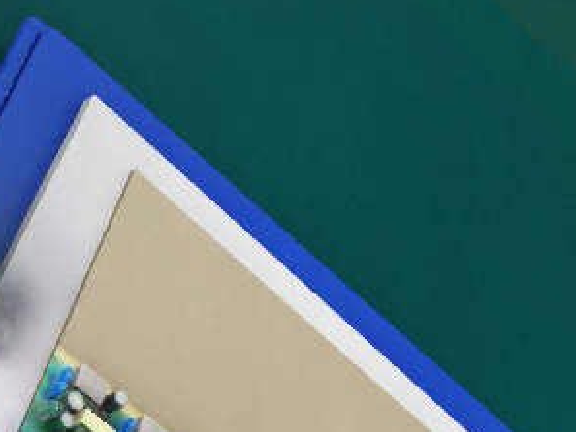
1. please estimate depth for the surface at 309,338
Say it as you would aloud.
One hundred one centimetres.
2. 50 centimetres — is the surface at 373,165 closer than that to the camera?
No.
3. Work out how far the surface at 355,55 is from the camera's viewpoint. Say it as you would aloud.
One hundred eighteen centimetres.
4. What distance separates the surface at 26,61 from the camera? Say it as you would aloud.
Ninety-eight centimetres.
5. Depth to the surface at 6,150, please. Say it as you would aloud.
Ninety-five centimetres.
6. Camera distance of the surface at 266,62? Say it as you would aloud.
One hundred fourteen centimetres.
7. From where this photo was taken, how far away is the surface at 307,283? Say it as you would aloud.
One hundred four centimetres.
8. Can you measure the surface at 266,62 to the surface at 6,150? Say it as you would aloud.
Twenty-one centimetres.
